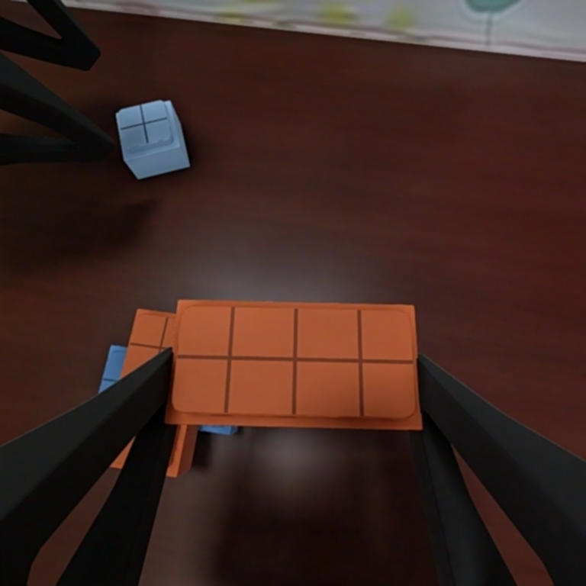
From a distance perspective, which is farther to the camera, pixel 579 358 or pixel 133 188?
pixel 133 188

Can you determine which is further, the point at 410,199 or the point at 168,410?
the point at 410,199

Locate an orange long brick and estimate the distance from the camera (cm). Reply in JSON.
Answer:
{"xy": [318, 378], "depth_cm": 9.4}

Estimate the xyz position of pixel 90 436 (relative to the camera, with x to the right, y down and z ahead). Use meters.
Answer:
(-0.033, 0.023, 0.062)

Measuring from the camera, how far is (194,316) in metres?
0.098

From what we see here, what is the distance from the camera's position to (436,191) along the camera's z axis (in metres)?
0.223

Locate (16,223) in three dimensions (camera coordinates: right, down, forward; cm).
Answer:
(-15.9, -4.0, 22.3)

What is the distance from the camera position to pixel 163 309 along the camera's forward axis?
20.8 cm

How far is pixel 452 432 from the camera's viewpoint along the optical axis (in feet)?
0.256

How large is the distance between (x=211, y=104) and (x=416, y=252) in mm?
155

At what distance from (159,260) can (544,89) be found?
0.254 m

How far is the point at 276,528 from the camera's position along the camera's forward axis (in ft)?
0.587

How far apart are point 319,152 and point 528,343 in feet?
0.509

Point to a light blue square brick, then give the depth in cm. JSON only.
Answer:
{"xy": [160, 154], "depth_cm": 21.4}

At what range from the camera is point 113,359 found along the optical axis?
0.177m

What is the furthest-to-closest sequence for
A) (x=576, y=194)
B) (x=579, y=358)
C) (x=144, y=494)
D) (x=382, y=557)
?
1. (x=576, y=194)
2. (x=579, y=358)
3. (x=382, y=557)
4. (x=144, y=494)

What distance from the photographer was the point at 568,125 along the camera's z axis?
0.762 feet

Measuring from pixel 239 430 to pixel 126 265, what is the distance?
10.8cm

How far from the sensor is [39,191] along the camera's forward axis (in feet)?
0.751
